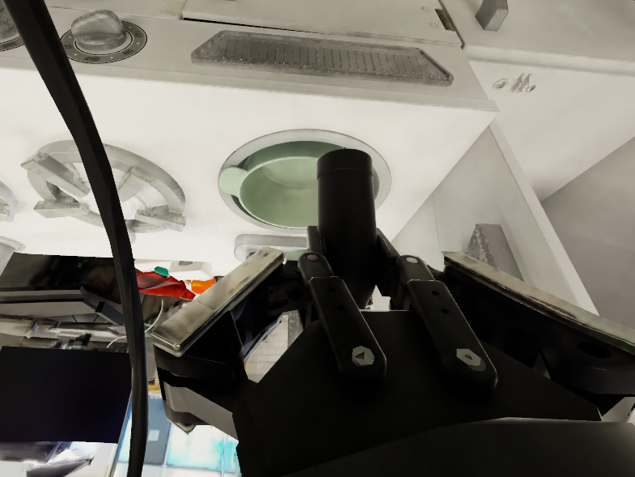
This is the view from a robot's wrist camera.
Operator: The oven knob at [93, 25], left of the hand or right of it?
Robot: left
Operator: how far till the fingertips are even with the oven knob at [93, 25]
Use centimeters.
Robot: 8
